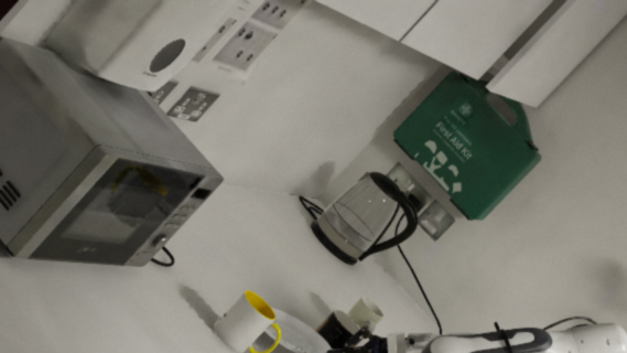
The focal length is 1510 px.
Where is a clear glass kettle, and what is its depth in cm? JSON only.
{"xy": [342, 221], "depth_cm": 404.3}
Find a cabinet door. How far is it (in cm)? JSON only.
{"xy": [539, 66], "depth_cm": 381.8}
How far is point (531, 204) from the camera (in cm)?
420.4
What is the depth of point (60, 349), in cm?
241.0
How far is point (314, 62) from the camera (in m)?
3.620
